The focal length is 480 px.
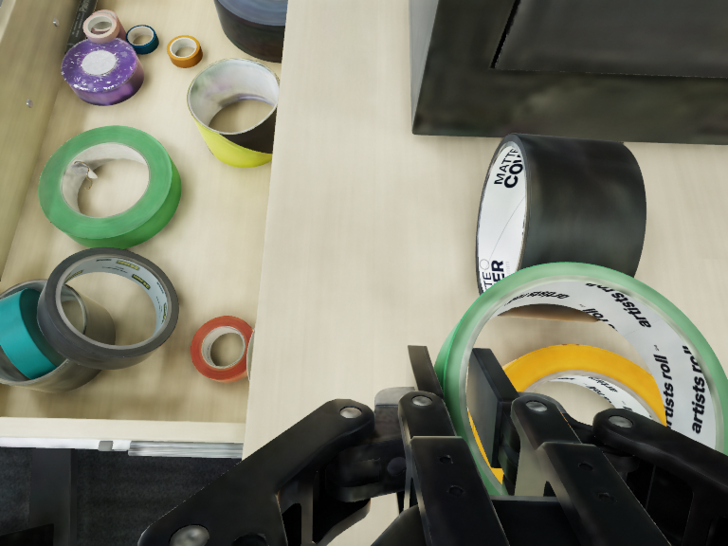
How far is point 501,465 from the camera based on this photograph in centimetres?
13.0

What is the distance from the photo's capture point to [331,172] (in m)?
0.296

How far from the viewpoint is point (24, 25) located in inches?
17.55

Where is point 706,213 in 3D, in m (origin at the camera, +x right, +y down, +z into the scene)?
(0.210, -0.036, 0.296)

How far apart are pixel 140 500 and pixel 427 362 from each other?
3.586ft

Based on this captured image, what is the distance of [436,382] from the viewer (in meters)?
0.137

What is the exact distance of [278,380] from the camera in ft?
0.825

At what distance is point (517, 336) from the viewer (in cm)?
26.4

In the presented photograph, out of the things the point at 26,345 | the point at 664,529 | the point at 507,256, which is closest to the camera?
the point at 664,529

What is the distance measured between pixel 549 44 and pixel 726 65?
9.5 cm

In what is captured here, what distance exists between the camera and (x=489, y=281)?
0.265m

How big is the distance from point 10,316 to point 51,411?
0.094 metres

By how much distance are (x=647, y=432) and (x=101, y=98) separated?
0.539 metres

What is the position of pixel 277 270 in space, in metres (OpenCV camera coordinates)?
(-0.049, -0.001, 0.273)

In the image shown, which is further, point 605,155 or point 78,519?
point 78,519

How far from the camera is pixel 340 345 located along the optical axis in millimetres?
259

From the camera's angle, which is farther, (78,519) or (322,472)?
(78,519)
